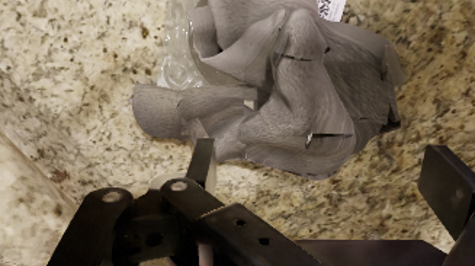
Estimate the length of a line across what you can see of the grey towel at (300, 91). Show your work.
Real size ≈ 21.3 cm
Opposite edges: (196, 51), (397, 130)
Size in the image = √((397 − 196)² + (130 − 51)²) = 216 px
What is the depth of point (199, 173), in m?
0.13
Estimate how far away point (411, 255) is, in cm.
9.2
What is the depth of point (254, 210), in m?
0.49
